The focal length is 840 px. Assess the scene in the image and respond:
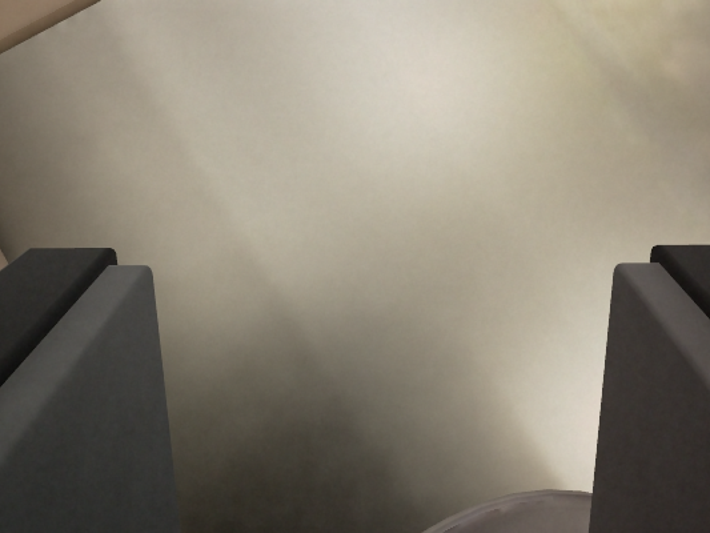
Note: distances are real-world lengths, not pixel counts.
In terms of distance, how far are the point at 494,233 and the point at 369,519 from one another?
4.06 inches

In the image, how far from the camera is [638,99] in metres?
0.286

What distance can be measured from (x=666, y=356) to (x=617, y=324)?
0.011 m

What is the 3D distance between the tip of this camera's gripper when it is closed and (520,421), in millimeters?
217

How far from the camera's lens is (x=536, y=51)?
0.291 metres

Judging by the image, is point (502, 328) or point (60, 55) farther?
point (60, 55)

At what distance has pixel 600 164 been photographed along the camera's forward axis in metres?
0.284

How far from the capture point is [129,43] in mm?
306

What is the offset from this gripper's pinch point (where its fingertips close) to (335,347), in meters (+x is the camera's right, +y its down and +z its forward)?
(-0.009, 0.015, 0.217)

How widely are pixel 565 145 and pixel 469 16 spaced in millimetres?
57

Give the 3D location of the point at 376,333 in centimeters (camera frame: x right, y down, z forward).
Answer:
(0.7, 2.3, 28.2)

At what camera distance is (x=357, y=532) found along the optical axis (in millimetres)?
273

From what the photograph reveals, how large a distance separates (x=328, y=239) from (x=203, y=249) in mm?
44

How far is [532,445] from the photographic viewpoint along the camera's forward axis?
0.272m

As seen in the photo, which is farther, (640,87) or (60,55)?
(60,55)

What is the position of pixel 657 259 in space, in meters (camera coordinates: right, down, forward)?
(0.022, -0.001, 0.060)

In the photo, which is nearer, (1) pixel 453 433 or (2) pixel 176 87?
(1) pixel 453 433

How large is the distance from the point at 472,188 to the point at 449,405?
7.4cm

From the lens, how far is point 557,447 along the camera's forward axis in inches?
10.68

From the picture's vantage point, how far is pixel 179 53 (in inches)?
11.96

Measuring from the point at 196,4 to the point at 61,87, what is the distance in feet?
0.188

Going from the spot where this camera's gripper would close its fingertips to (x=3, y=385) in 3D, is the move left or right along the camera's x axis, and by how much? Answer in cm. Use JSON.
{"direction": "left", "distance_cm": 2.1}

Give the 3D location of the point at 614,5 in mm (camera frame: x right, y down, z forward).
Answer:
(90, -91, 291)

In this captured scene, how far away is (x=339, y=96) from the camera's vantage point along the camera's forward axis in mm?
296

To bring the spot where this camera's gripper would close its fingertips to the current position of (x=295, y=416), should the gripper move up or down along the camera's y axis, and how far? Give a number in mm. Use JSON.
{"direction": "down", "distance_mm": 38}
